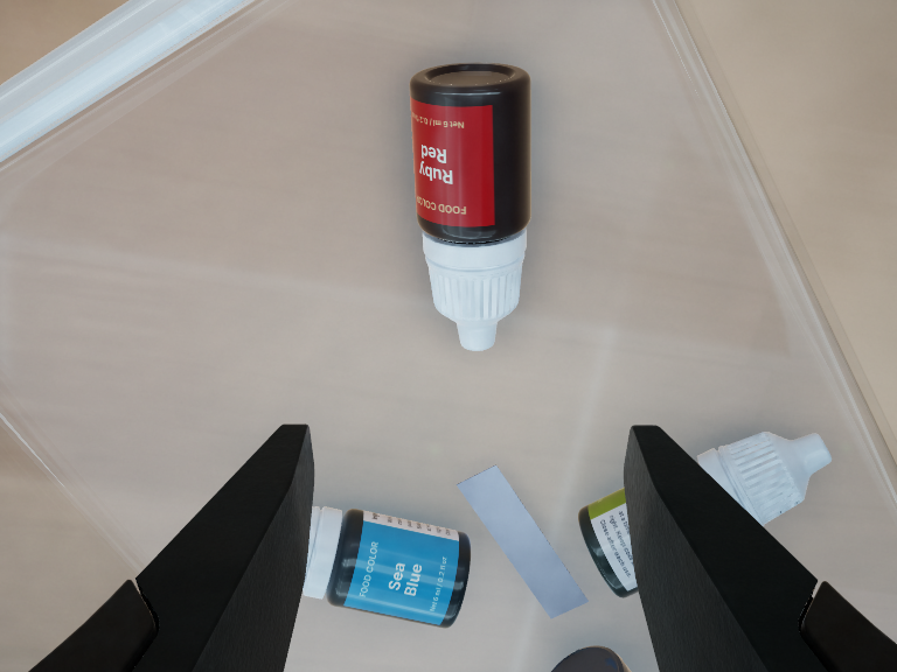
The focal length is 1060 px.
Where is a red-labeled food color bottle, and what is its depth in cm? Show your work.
Pixel: (464, 119)
Edge pixels: (469, 63), (478, 243)
Size in the image = sqrt((478 - 469)^2 + (243 - 63)^2) = 180 px
Physical size: about 2.9 cm
Depth = focal length * physical size / size in the image = 1060 * 2.9 / 180 = 17.1 cm
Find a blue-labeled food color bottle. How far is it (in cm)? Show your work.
Pixel: (356, 543)
Edge pixels: (375, 614), (395, 516)
Size in the image = sqrt((395 - 375)^2 + (614 - 516)^2) = 100 px
Physical size: about 1.9 cm
Depth = focal length * physical size / size in the image = 1060 * 1.9 / 100 = 20.1 cm
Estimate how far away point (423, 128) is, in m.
0.160
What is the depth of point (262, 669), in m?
0.112
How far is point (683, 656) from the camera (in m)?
0.112
